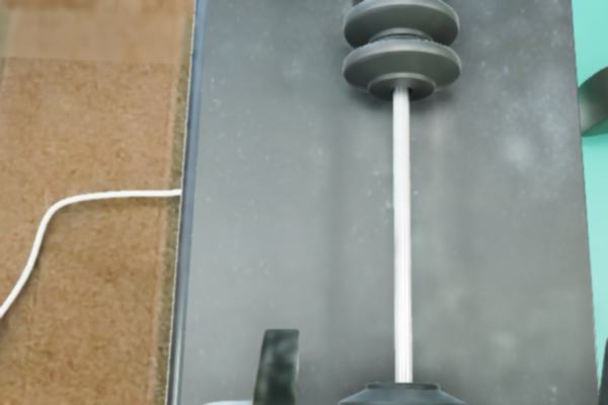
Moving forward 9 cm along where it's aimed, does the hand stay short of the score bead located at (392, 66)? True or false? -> false
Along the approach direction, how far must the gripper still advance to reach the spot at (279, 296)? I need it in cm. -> 4.3 cm
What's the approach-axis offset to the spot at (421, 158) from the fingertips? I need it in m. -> 0.064 m
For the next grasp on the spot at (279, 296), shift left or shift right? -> left
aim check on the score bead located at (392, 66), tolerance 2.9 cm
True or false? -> false
